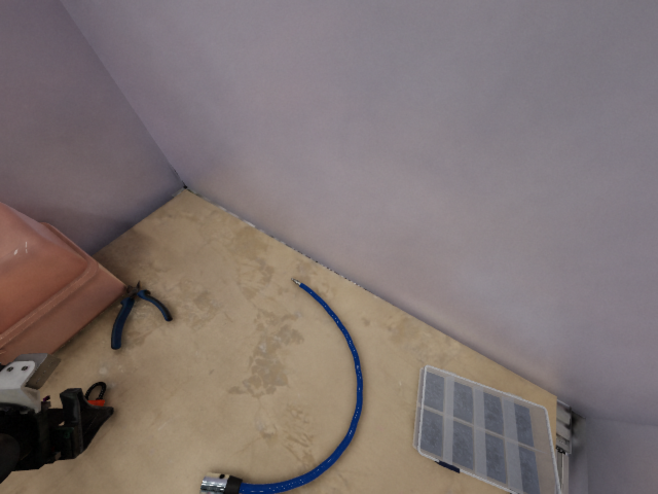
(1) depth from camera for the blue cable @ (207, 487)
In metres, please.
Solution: 0.343
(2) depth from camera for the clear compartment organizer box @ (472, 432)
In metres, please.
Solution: 0.381
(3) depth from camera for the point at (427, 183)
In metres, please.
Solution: 0.263
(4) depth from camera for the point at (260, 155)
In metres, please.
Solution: 0.402
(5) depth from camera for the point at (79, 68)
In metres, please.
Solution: 0.448
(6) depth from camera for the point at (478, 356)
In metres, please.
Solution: 0.480
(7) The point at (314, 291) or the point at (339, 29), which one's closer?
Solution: point at (339, 29)
